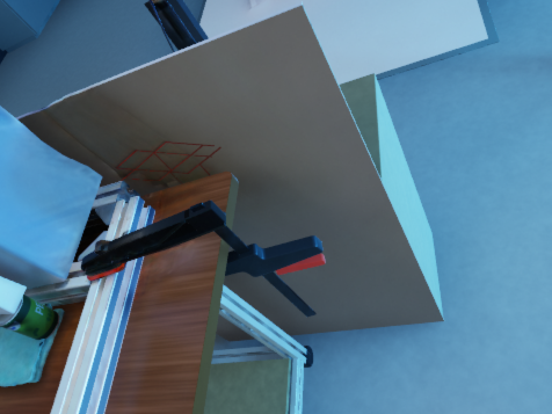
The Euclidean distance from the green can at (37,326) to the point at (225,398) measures 65.0 cm.
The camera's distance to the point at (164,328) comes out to 50.3 cm.
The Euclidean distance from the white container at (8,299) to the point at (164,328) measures 19.3 cm.
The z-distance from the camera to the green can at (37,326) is 55.6 cm.
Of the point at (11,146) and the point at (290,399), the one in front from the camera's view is the point at (11,146).
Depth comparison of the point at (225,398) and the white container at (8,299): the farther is the point at (225,398).
